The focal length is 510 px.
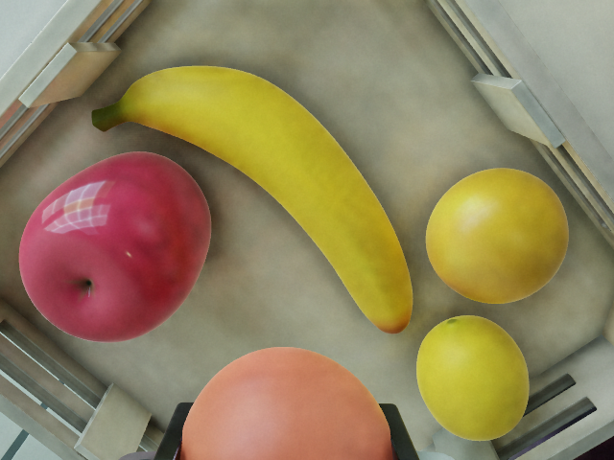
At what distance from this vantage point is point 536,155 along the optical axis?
249 mm

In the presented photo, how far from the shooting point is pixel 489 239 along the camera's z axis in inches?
8.17

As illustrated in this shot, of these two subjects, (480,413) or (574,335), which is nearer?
(480,413)

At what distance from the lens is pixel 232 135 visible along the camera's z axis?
208 mm

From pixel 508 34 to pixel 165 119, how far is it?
137 millimetres

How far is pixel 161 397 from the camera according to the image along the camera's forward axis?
29.8 centimetres

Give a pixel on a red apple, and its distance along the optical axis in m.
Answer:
[124, 216], 0.193 m

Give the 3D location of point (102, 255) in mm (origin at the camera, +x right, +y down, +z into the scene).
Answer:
(-78, 10, 189)

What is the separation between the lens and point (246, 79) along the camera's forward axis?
0.696 feet

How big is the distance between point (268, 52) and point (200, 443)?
0.552ft

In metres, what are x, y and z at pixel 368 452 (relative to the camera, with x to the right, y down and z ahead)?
(0.018, 0.064, 0.145)

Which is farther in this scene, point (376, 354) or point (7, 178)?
point (376, 354)

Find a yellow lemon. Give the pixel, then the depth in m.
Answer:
(485, 381), 0.232 m

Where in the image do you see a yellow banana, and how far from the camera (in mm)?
(249, 114), 207 mm

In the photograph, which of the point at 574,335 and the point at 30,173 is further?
the point at 574,335

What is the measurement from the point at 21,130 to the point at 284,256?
14.1cm

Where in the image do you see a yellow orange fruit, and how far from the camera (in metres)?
(490, 235), 0.207 metres

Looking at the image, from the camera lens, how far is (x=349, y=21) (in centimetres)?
22.8

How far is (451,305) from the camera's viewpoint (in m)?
0.278

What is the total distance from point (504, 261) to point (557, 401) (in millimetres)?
113

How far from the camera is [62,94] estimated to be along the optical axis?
0.698ft
